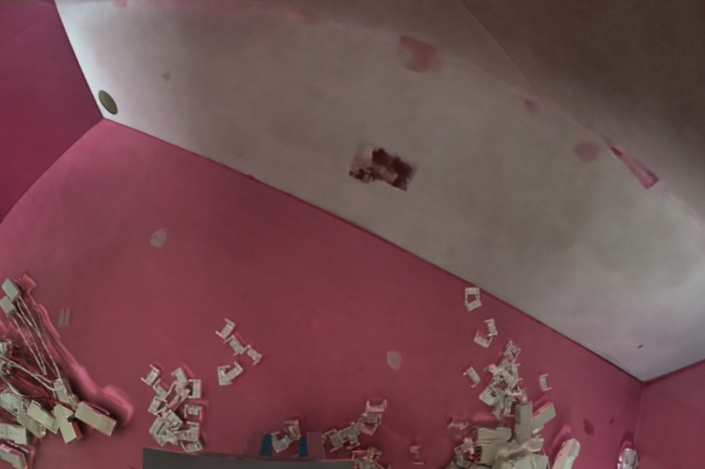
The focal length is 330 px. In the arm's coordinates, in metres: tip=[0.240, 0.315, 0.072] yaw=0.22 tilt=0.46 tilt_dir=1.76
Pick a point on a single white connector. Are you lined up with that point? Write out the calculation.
Single white connector: pixel (622, 461)
Going straight down, the gripper lands at: (289, 447)
Gap right in the image ≈ 0.252 m
Gap up in the image ≈ -0.059 m
Image right, in the arm's axes = (cos(yaw), sin(yaw)) = (cos(0.22), sin(0.22)) = (0.976, 0.218)
Image up, in the arm's axes = (-sin(yaw), cos(yaw)) = (-0.218, 0.976)
Move = gap right · image right + gap up · image up = 0.252 · (0.976, 0.218) + (-0.059) · (-0.218, 0.976) = (0.259, -0.003) m
Goal = tip + move = (0.240, 0.315) + (0.259, -0.003) = (0.499, 0.312) m
Distance to move = √(0.259² + (-0.003)²) = 0.259 m
Lined up (within 0.02 m)? 0.259 ≥ 0.02, so no
